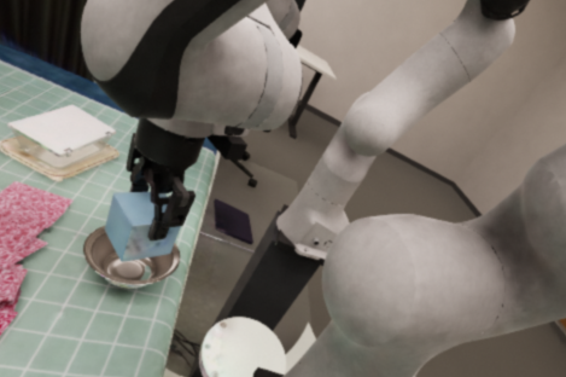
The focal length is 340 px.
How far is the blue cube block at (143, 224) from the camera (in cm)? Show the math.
True span: about 9.5 cm
Edges: (143, 192), (143, 258)
Span in pixels = 258 - 192 = 66 px
Depth = focal length * true span / span in pixels = 340 * 9.5 / 66 = 48.9 cm
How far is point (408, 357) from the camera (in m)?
0.255
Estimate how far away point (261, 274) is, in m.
0.876
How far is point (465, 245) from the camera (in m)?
0.253
